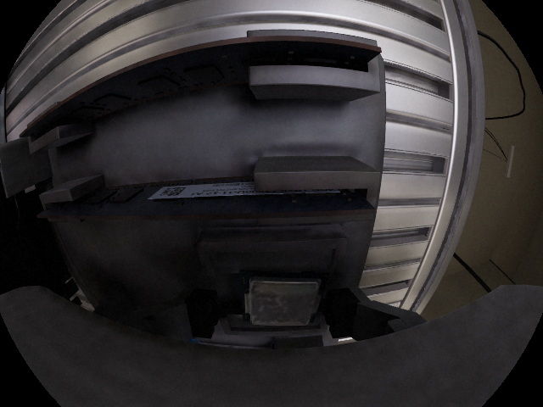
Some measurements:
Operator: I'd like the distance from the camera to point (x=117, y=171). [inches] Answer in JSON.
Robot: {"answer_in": 3}
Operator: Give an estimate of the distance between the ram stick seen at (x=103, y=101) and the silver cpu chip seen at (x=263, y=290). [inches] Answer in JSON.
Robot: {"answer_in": 4}
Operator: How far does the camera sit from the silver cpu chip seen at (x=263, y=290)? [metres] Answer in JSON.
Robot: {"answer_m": 0.08}
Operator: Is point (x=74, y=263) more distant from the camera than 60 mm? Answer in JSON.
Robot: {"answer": true}
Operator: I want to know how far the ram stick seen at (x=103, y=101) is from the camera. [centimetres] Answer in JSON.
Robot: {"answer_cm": 4}
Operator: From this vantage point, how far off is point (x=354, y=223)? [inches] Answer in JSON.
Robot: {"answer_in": 3}
